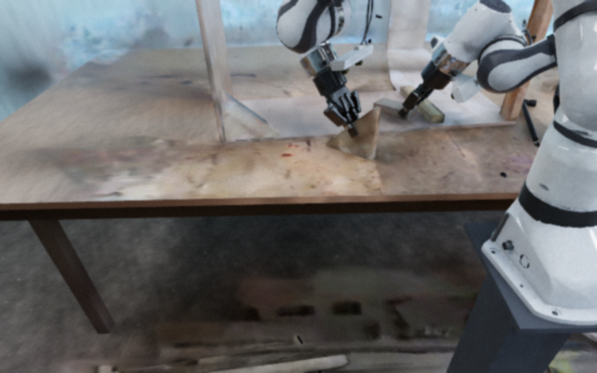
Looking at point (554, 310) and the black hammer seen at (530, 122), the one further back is the black hammer seen at (530, 122).
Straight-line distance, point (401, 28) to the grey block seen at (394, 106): 28.7 in.
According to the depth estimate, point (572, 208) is 21.7 in from the camera.
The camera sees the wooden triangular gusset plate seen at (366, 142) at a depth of 36.7 in.
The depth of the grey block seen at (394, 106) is 42.9 in.
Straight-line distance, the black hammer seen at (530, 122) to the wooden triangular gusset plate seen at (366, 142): 20.4 in.
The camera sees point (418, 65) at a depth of 58.9 in.
